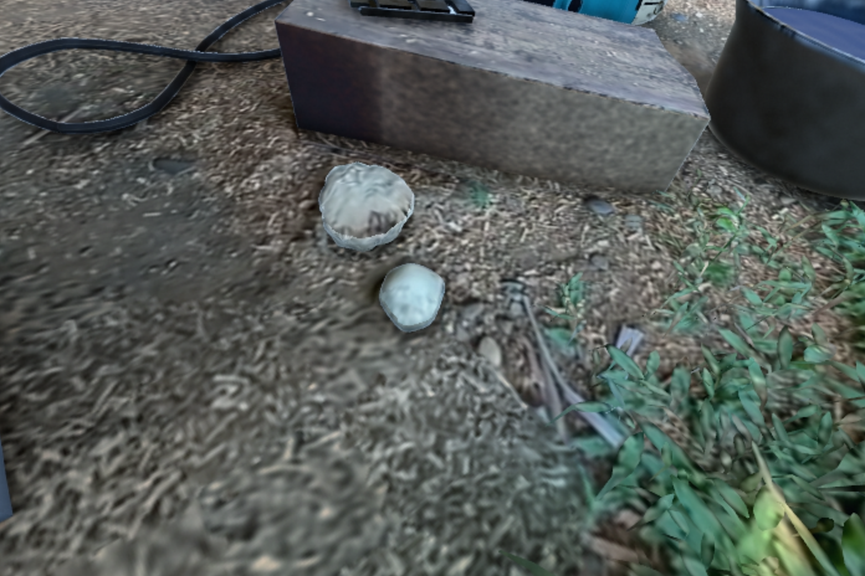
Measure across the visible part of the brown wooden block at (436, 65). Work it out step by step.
Real span ≈ 26.4 cm
Opposite edges: (276, 31), (707, 124)
Span in pixels = √((707 − 276)² + (124 − 31)²) = 441 px
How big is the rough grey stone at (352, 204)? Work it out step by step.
Real span ≈ 5.1 cm
Opposite edges: (319, 196), (408, 218)
Span in pixels = √((408 − 319)² + (218 − 196)²) = 92 px
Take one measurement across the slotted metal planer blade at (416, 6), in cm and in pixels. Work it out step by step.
Real span ≈ 8.2 cm
Opposite edges: (348, 0), (474, 11)
Span in pixels = √((474 − 348)² + (11 − 0)²) = 126 px
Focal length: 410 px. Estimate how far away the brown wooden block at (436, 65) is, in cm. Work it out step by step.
Depth = focal length × real span ÷ span in pixels = 410 × 26.4 ÷ 441 = 24.5 cm
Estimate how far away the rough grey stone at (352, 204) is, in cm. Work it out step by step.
Depth = focal length × real span ÷ span in pixels = 410 × 5.1 ÷ 92 = 22.7 cm
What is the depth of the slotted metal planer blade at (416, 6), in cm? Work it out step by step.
Depth = focal length × real span ÷ span in pixels = 410 × 8.2 ÷ 126 = 26.7 cm
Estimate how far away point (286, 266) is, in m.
0.220
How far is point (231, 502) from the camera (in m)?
0.152
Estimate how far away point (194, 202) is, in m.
0.242
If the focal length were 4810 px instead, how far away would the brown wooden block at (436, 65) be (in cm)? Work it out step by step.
Depth = focal length × real span ÷ span in pixels = 4810 × 26.4 ÷ 441 = 287.9 cm
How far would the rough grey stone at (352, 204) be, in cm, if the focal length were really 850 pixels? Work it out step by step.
Depth = focal length × real span ÷ span in pixels = 850 × 5.1 ÷ 92 = 47.1 cm
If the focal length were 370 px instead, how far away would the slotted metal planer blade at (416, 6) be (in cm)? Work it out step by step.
Depth = focal length × real span ÷ span in pixels = 370 × 8.2 ÷ 126 = 24.1 cm
